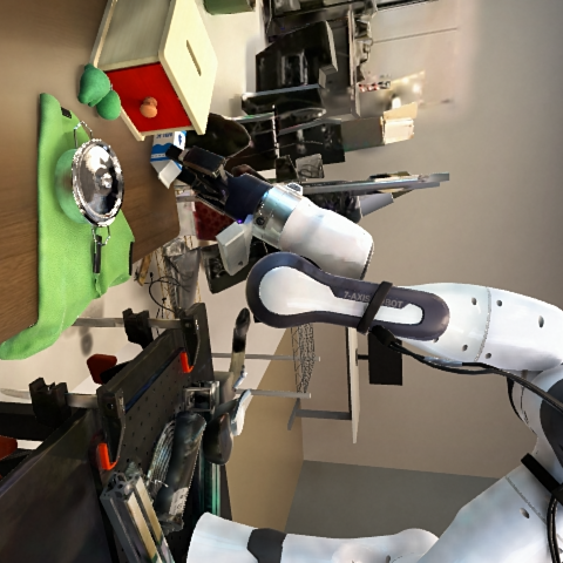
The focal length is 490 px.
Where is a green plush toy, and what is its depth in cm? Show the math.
Position in the image: (89, 92)
Edge pixels: (81, 79), (120, 107)
Apparent size = √((120 - 81)² + (107 - 79)²) = 48 px
Real size ≈ 5.8 cm
Depth = focal length · real size / apparent size = 490 · 5.8 / 48 = 59.2 cm
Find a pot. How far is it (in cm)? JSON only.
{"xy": [81, 217], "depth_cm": 57.1}
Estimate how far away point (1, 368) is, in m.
1.438
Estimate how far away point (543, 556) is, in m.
0.611
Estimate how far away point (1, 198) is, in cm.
49.0
